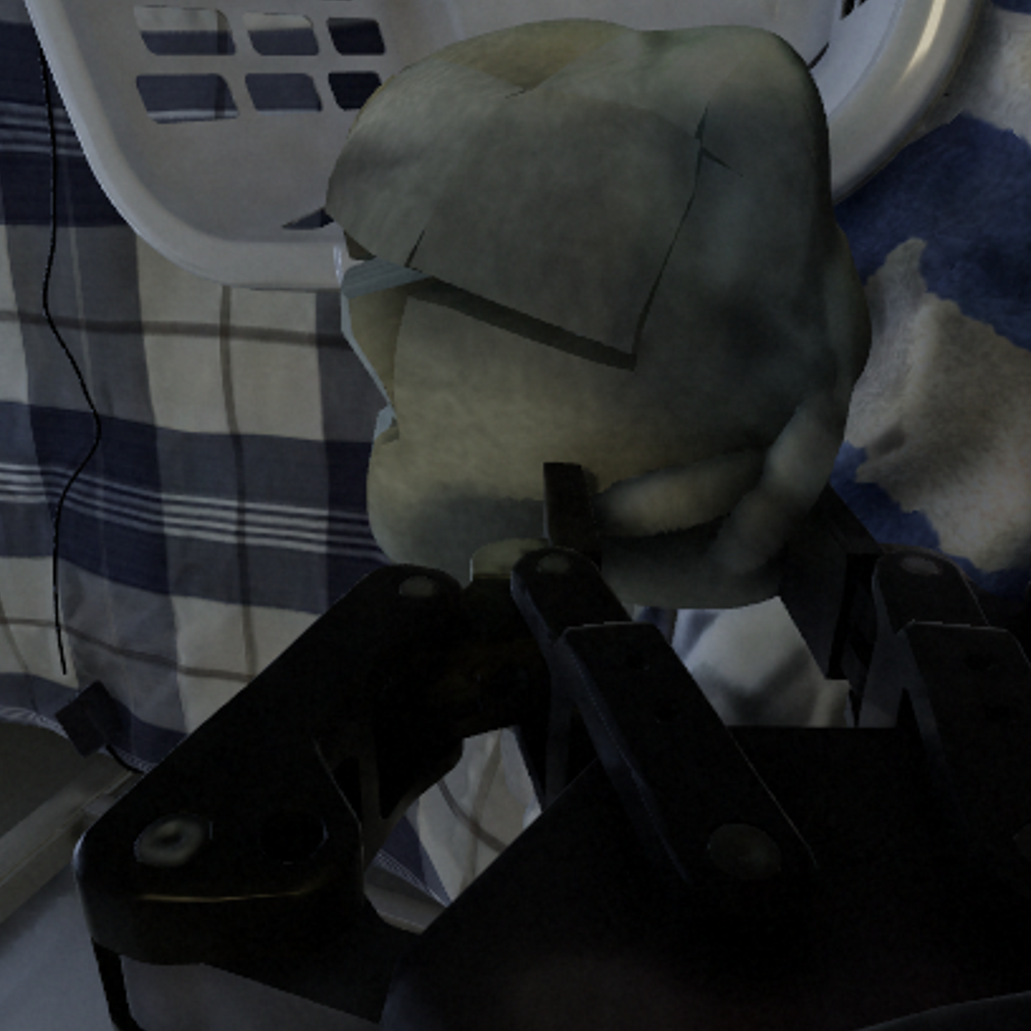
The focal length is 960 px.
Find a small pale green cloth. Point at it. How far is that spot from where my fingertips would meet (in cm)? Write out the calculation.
Where the fingertips would meet: at (674, 514), depth ≈ 17.7 cm
Small pale green cloth: at (665, 168), depth ≈ 14.5 cm
Forward = object depth - fingertip depth = 14.5 - 17.7 = -3.2 cm
Right of the fingertips ≈ -0.6 cm
Down from the fingertips ≈ -5.3 cm
Distance = √(forward² + right² + down²) = √((-3.2)² + (-0.6)² + (-5.3)²) = 6.2 cm
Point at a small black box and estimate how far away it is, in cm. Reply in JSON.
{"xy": [84, 731], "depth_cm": 97.7}
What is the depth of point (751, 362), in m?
0.15
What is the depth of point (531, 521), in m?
0.18
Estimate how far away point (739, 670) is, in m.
0.33
